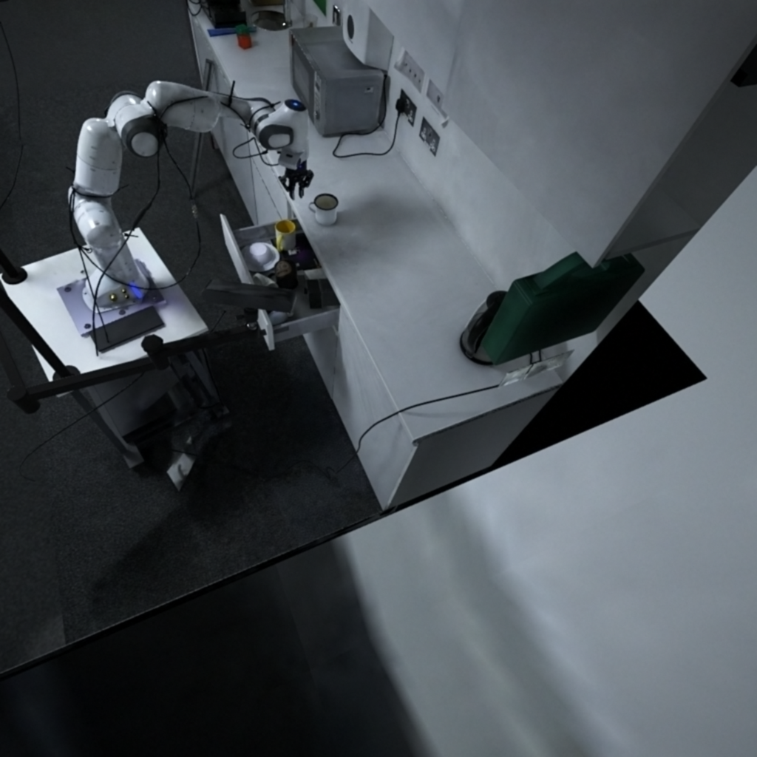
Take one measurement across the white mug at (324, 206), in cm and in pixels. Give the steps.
True size ≈ 11.2 cm
Endpoints: (315, 197), (336, 218)
Size in pixels = √((336 − 315)² + (218 − 197)²) = 30 px
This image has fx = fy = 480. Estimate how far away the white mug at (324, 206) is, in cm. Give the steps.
Depth = focal length × true size / size in pixels = 480 × 11.2 / 30 = 179.2 cm
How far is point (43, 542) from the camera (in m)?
1.990
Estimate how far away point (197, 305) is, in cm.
270.9
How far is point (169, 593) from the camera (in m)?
1.949
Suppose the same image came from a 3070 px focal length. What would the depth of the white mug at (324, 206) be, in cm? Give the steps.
Depth = focal length × true size / size in pixels = 3070 × 11.2 / 30 = 1146.1 cm
